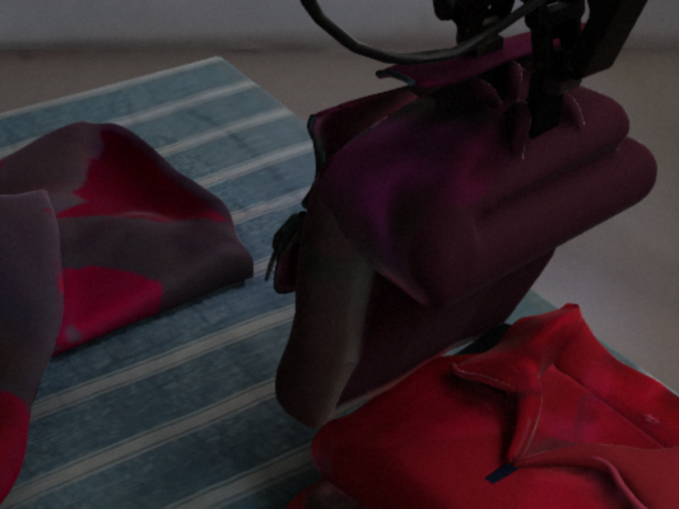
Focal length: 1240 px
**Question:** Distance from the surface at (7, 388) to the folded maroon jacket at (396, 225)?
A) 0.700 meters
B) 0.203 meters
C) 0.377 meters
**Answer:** C) 0.377 meters

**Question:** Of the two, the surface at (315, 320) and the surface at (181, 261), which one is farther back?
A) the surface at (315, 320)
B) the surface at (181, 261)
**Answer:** B) the surface at (181, 261)

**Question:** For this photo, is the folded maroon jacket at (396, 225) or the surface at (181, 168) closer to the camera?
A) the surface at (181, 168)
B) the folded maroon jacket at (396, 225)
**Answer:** B) the folded maroon jacket at (396, 225)

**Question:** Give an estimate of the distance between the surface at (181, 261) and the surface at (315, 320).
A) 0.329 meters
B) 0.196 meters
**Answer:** A) 0.329 meters

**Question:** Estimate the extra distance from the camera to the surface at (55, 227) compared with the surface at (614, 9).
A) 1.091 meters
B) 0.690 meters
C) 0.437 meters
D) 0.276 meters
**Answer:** C) 0.437 meters

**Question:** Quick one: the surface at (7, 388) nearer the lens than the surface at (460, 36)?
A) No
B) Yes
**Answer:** A) No

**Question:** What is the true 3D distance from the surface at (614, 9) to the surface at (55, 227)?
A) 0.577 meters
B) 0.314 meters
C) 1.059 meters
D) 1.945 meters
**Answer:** A) 0.577 meters

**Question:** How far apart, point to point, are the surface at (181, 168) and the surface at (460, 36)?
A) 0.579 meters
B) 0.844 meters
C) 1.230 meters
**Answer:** A) 0.579 meters

